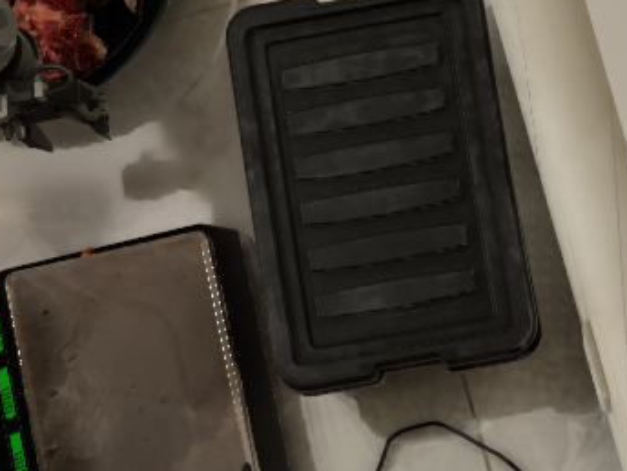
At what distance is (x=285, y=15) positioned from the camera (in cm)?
347.4

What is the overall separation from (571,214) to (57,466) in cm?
74.3

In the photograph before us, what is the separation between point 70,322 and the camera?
348.2 centimetres

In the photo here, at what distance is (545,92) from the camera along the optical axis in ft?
8.962

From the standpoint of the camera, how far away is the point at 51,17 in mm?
3637

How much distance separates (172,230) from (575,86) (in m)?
1.421

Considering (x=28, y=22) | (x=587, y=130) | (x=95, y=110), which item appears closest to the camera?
(x=587, y=130)

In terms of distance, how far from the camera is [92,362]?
347.0 cm

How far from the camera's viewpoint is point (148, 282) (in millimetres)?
3486

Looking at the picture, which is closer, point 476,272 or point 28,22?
point 476,272

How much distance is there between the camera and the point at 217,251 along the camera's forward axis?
350.9 centimetres

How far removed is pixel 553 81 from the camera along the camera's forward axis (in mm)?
2491

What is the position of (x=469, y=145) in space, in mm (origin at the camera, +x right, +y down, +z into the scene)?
(162, -94, 3431)

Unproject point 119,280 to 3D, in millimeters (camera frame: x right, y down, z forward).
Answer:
(-206, 47, 3489)

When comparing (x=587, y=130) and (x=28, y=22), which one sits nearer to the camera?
(x=587, y=130)

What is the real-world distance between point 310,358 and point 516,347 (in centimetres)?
21.3

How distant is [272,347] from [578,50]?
59.30 inches
